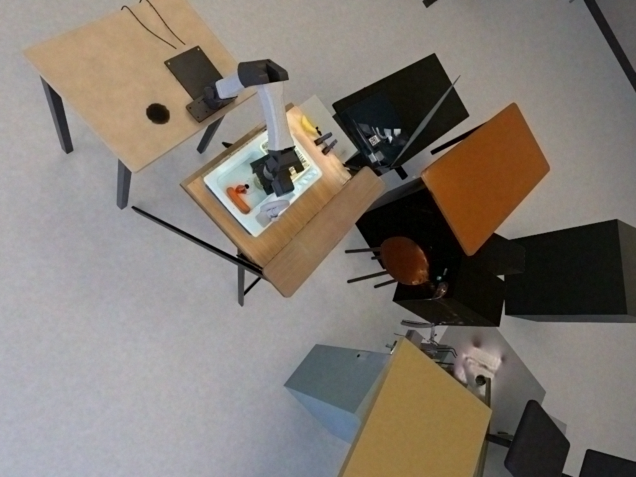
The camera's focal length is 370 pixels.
[request] For this image, determine the depth of the spot at 386,140.
[reply] 1.80 m
[request] Which is further into the scene, the gray faucet at pixel 274,215 or the stool at pixel 412,272?
[reply] The stool
[request] how far away is the spot at 293,282 from the camera in this shot
[reply] 1.28 m
[request] What's the spatial distance between the gray faucet at pixel 274,215 and the stool at pixel 412,272?
[reply] 1.10 m
[request] what is distance of the spot at 104,99 to the camera
[reply] 1.20 m
